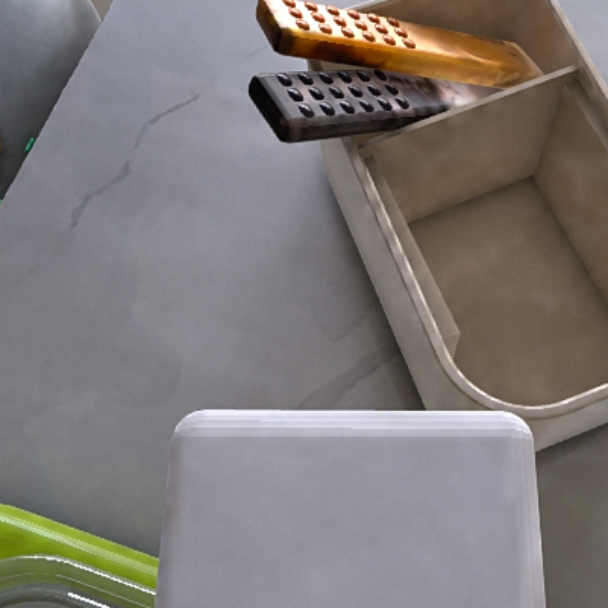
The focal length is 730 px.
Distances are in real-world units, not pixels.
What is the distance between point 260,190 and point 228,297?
2.77 inches

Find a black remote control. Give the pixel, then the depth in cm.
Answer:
[355,109], 31.2 cm

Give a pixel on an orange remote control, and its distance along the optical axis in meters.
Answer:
(328, 38), 0.318 meters

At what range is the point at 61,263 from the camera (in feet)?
1.42

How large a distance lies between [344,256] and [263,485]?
0.26 meters

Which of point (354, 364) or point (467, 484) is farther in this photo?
point (354, 364)

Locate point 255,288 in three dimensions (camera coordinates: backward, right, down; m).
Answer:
(-0.414, -0.027, -0.008)

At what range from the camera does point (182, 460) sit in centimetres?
17.5

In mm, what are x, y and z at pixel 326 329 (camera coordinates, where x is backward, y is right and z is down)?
(-400, 13, 14)

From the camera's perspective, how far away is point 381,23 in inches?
13.65

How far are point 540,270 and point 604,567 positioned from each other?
0.16 meters

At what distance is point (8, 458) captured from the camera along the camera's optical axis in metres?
0.39

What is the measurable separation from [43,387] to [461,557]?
302mm

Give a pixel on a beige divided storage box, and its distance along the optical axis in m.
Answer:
(493, 214), 0.409 m

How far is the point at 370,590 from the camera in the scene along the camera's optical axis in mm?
160

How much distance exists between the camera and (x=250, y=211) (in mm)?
433

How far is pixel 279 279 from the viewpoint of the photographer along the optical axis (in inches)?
16.33

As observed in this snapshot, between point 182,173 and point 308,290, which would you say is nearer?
point 308,290

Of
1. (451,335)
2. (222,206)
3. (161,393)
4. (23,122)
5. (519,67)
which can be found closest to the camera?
(451,335)

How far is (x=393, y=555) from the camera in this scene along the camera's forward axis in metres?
0.16
